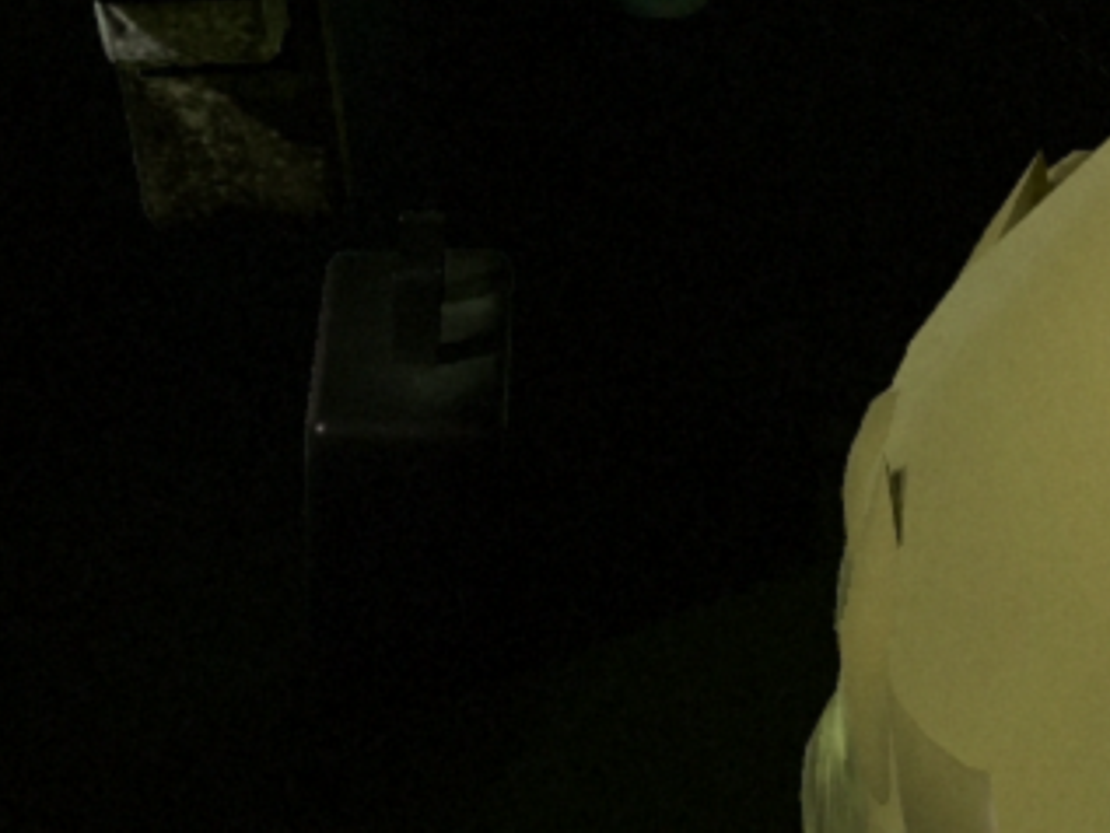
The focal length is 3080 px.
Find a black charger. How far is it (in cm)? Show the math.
Position in the image: (425, 467)
Edges: (393, 674), (416, 214)
Size in the image = sqrt((416 - 393)**2 + (674 - 214)**2) = 461 px
Real size ~ 6.1 cm
Distance from the camera = focal length * real size / size in the image = 3080 * 6.1 / 461 = 40.8 cm
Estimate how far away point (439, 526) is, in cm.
39.0
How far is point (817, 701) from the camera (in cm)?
40.8
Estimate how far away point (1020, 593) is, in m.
0.220
